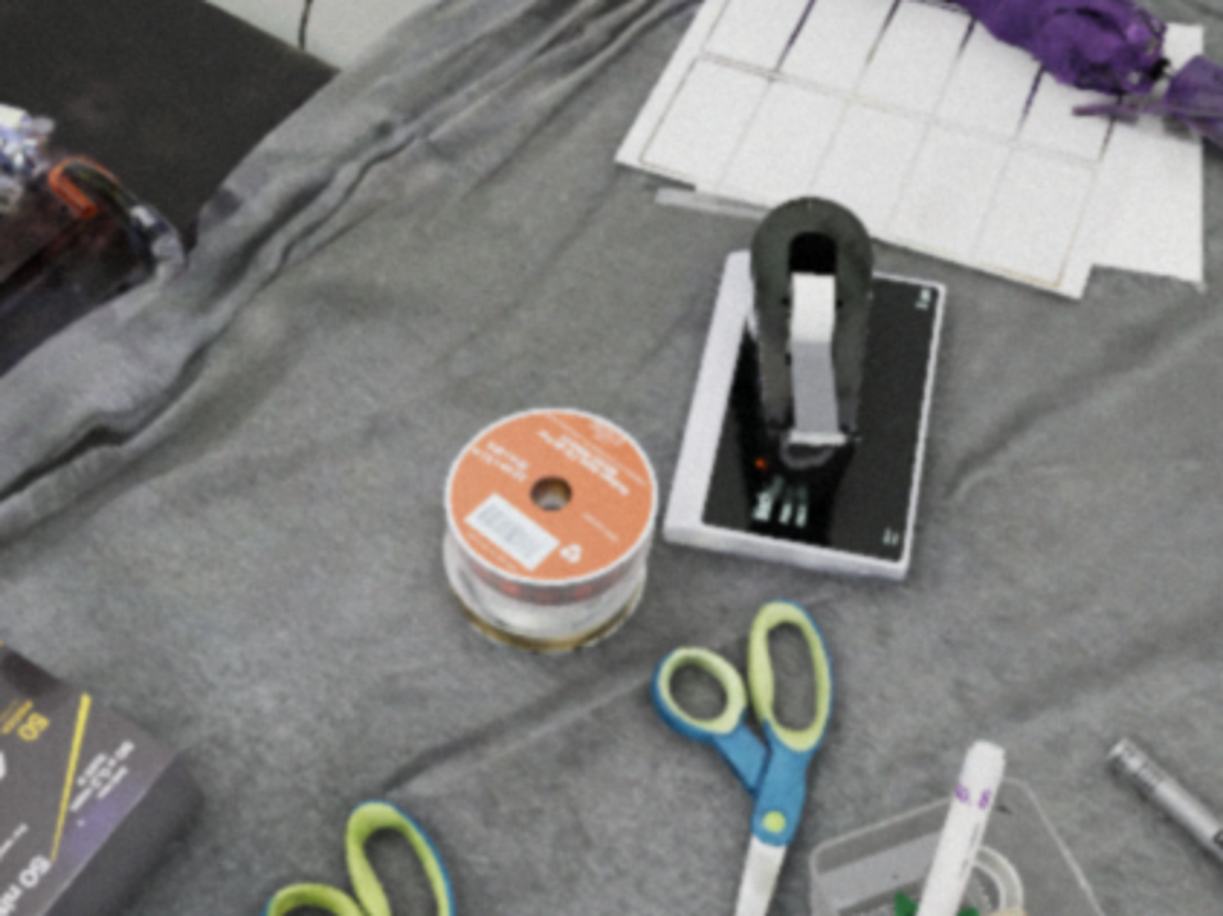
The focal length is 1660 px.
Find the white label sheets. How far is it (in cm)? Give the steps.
Pixel: (778, 50)
Opposite edges: (675, 51), (1117, 183)
Size in the image = √((1117 − 675)² + (183 − 51)²) = 461 px
True size ≈ 28.1 cm
Distance = focal length × true size ÷ size in the image = 1660 × 28.1 ÷ 461 = 101.2 cm
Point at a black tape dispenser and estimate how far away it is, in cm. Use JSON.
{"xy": [810, 401], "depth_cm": 79.6}
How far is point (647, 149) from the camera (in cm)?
99.3
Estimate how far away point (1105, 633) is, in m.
0.813
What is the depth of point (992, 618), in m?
0.817
